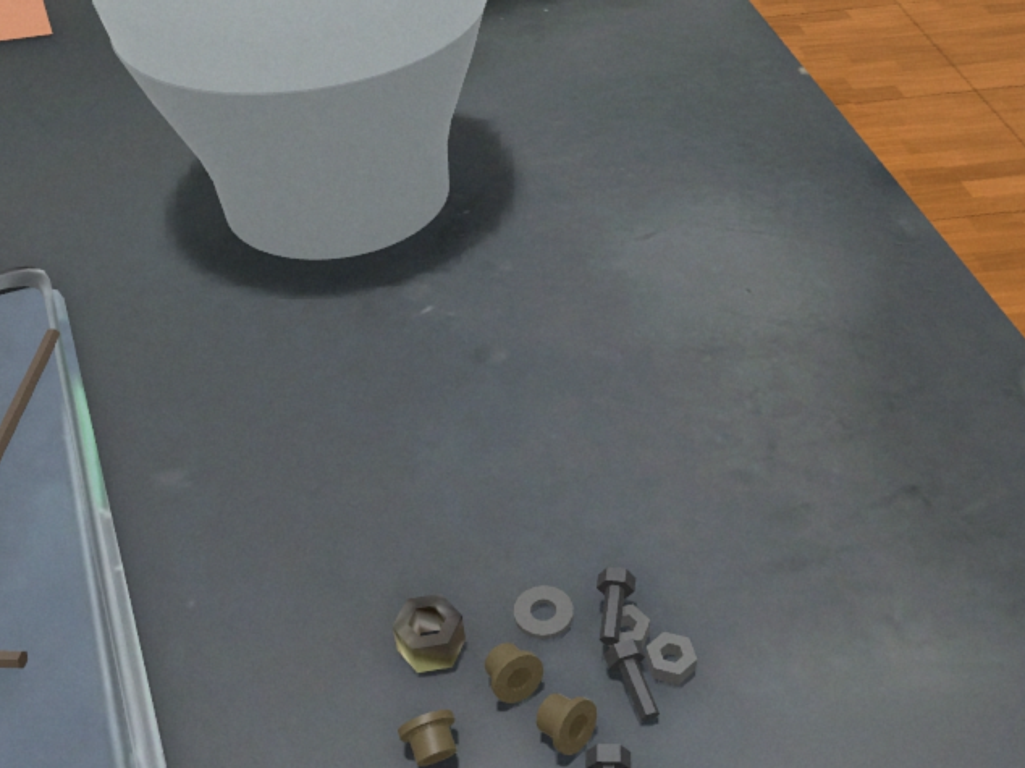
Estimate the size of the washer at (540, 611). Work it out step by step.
True size ≈ 1.6 cm
Edge pixels: (514, 611), (573, 611)
Apparent size = 573 − 514 = 59 px
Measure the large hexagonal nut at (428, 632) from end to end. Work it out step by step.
True size ≈ 1.9 cm
Edge pixels: (423, 596), (435, 669)
Apparent size = √((435 − 423)² + (669 − 596)²) = 74 px
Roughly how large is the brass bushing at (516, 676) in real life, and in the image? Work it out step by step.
True size ≈ 1.4 cm
Edge pixels: (491, 651), (531, 691)
Apparent size = √((531 − 491)² + (691 − 651)²) = 57 px
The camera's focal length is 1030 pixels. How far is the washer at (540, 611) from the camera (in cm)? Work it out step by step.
Depth = focal length × true size ÷ apparent size = 1030 × 1.6 ÷ 59 = 27.9 cm
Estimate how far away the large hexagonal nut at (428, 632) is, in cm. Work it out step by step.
Depth = focal length × true size ÷ apparent size = 1030 × 1.9 ÷ 74 = 26.4 cm
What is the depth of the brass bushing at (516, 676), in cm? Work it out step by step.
Depth = focal length × true size ÷ apparent size = 1030 × 1.4 ÷ 57 = 25.3 cm
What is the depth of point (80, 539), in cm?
30.0
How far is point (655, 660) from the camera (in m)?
0.259
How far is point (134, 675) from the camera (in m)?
0.267
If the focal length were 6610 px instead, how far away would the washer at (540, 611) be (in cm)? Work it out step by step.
Depth = focal length × true size ÷ apparent size = 6610 × 1.6 ÷ 59 = 179.3 cm
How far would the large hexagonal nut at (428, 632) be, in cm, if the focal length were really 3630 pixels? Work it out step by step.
Depth = focal length × true size ÷ apparent size = 3630 × 1.9 ÷ 74 = 93.2 cm
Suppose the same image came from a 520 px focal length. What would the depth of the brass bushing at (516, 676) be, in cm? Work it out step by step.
Depth = focal length × true size ÷ apparent size = 520 × 1.4 ÷ 57 = 12.8 cm
